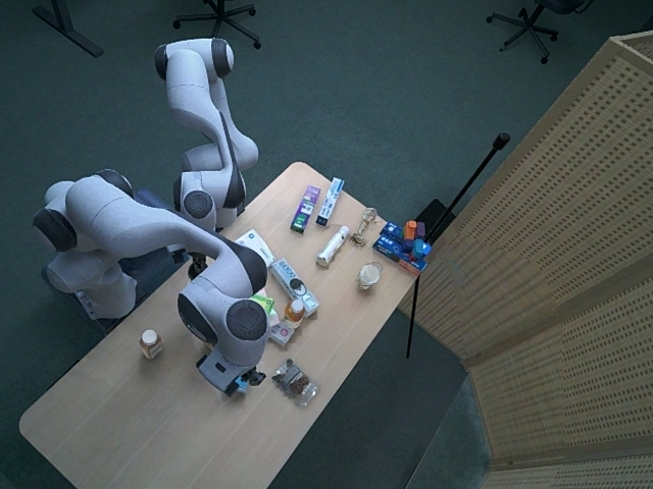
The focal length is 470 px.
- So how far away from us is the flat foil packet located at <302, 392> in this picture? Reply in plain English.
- 5.1 feet from the camera.
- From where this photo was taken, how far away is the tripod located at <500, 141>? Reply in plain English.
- The depth is 4.8 feet.
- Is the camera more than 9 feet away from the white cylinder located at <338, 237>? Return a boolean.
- False
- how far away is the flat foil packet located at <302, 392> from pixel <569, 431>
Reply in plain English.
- They're about 3.4 feet apart.
